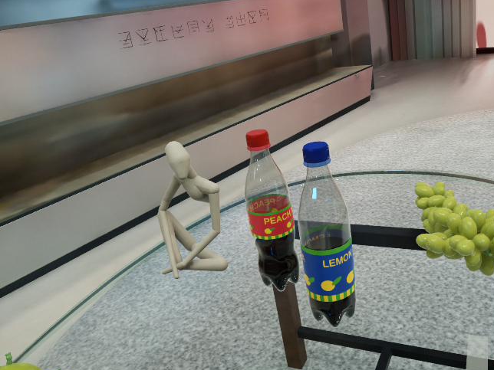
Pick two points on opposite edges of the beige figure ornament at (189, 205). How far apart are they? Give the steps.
Actual size ≈ 19.5 cm
Endpoints: (185, 149), (195, 270)
Size in pixels = √((195 - 185)² + (270 - 149)²) = 121 px
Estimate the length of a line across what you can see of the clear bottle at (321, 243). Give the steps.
Actual size ≈ 6.0 cm
Endpoints: (300, 246), (352, 240)
Size in pixels = √((352 - 300)² + (246 - 240)²) = 52 px
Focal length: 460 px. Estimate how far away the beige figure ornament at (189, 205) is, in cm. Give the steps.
Depth = focal length · actual size / size in pixels = 460 · 19.5 / 121 = 74.1 cm
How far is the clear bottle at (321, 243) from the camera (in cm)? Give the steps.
Depth = focal length · actual size / size in pixels = 460 · 6.0 / 52 = 53.1 cm
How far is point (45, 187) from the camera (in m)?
1.776
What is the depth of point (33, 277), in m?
1.593
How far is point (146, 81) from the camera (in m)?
1.875
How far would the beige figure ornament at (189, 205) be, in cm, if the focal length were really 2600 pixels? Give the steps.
Depth = focal length · actual size / size in pixels = 2600 · 19.5 / 121 = 419.0 cm
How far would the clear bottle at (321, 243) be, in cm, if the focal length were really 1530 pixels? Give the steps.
Depth = focal length · actual size / size in pixels = 1530 · 6.0 / 52 = 176.5 cm
